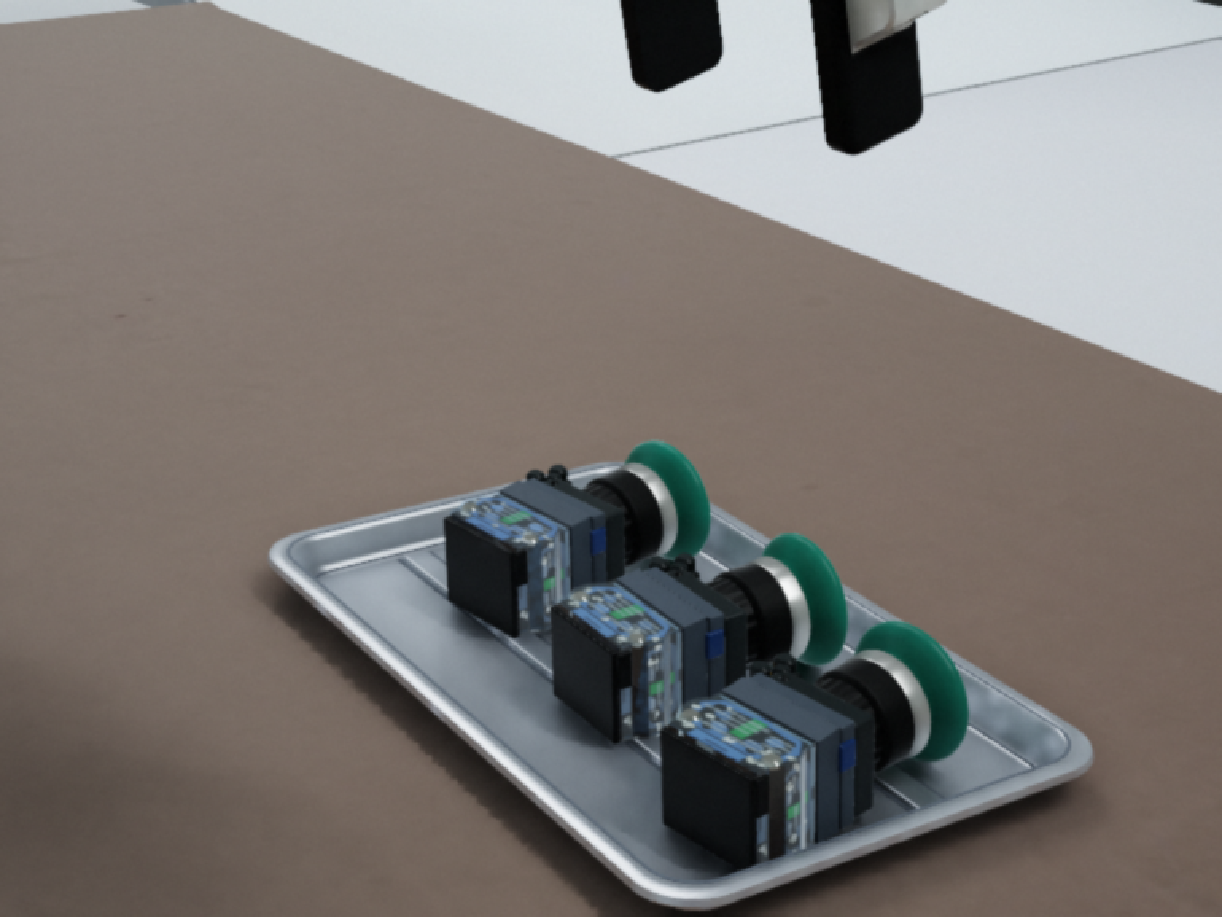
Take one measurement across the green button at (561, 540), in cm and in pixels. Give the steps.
Actual span ≈ 8.6 cm
Edge pixels: (447, 591), (701, 479)
Span in the image = √((701 - 447)² + (591 - 479)²) = 278 px
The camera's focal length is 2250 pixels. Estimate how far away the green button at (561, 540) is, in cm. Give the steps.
Depth = focal length · actual span / span in the image = 2250 · 8.6 / 278 = 69.6 cm
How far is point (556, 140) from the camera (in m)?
1.205
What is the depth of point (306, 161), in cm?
115.8
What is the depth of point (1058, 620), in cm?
69.5
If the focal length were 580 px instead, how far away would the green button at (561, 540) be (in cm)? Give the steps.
Depth = focal length · actual span / span in the image = 580 · 8.6 / 278 = 17.9 cm
